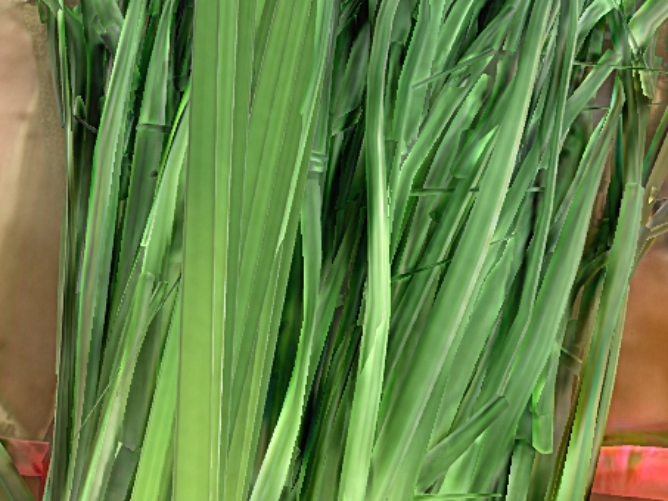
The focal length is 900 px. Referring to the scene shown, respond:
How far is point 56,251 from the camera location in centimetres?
33.0

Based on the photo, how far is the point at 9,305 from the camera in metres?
0.320

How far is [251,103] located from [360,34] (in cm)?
6.1

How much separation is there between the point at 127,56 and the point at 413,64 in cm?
10.3

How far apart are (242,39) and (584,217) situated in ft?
0.468

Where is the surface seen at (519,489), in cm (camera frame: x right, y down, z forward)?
(4.9, 6.4, 24.3)

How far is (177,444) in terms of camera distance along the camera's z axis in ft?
0.401

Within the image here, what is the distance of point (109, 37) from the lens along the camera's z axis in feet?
1.156

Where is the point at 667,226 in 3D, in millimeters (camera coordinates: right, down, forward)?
(106, -8, 296)

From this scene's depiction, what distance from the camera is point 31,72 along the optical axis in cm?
38.0

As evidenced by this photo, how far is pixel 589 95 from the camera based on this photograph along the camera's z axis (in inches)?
12.13

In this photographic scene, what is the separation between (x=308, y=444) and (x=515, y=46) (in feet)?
0.523

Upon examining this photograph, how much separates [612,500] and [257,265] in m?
0.125

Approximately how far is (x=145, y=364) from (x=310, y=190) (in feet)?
0.237

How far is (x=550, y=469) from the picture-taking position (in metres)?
0.258

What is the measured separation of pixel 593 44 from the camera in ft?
1.154

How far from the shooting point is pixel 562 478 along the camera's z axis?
9.54 inches

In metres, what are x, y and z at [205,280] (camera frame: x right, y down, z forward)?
(-0.020, 0.005, 0.140)
